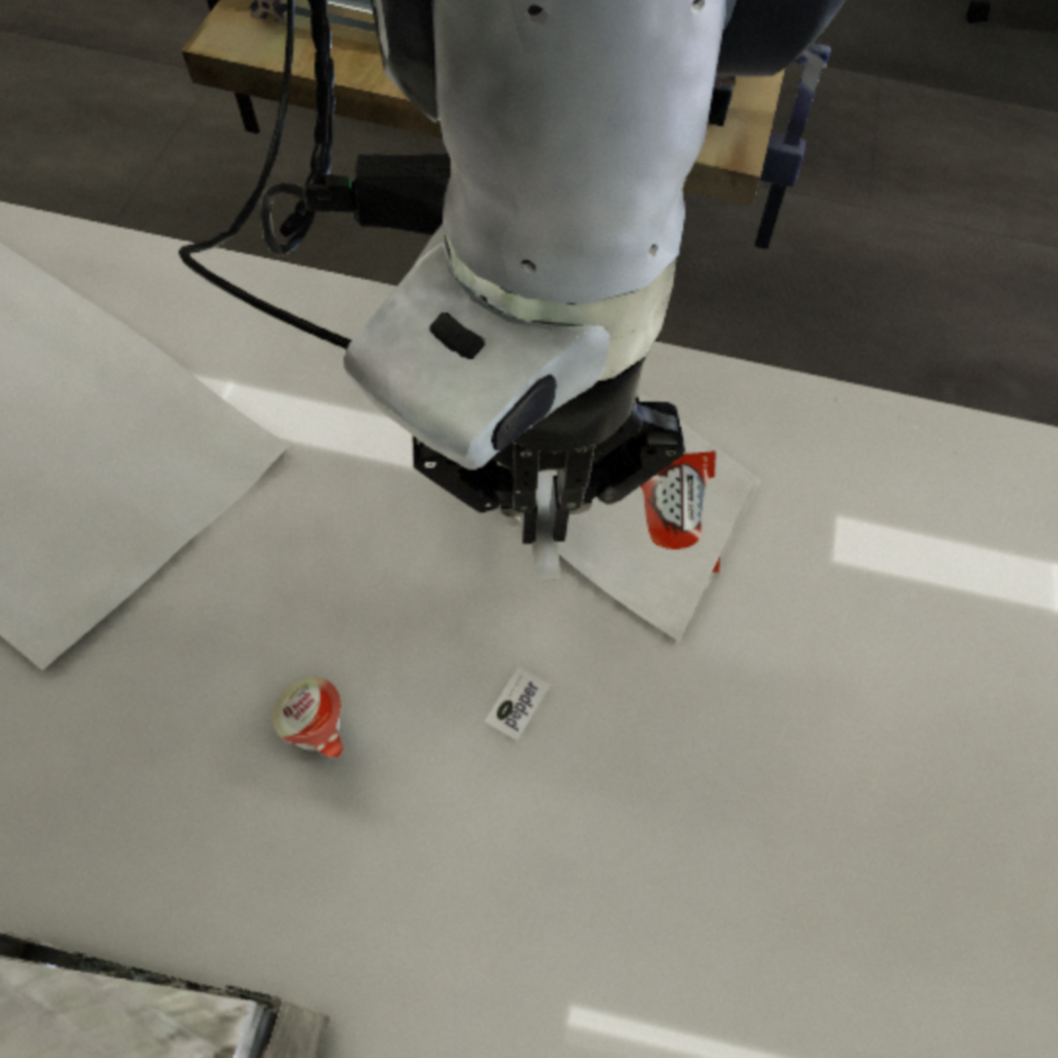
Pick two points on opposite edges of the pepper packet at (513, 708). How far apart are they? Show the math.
True span: about 3.4 cm
Edge pixels: (501, 730), (533, 675)
Apparent span = sqrt((533 - 501)^2 + (730 - 675)^2) = 64 px
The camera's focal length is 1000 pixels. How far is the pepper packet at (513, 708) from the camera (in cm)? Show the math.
Distance = focal length * true span / apparent span = 1000 * 3.4 / 64 = 53.1 cm
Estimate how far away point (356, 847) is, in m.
0.495
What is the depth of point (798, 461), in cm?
64.4
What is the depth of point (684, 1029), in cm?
46.4
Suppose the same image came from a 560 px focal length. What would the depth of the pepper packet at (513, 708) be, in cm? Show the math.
Distance = focal length * true span / apparent span = 560 * 3.4 / 64 = 29.8 cm
